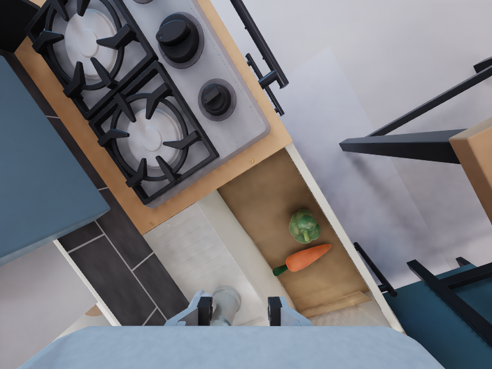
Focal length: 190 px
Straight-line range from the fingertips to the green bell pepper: 7.0 inches.
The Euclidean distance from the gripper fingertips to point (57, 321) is 7.0 inches.
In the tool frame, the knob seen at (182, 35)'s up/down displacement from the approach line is 10.5 inches up.
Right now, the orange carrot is 8.5 inches from the gripper tips.
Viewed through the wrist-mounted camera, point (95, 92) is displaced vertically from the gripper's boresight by 9.1 inches up.
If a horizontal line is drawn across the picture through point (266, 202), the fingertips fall below it.
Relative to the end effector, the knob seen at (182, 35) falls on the left.
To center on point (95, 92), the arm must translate left.
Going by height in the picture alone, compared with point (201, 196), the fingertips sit lower.
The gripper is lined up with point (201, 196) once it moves 2.4 inches to the left and 3.5 inches up.
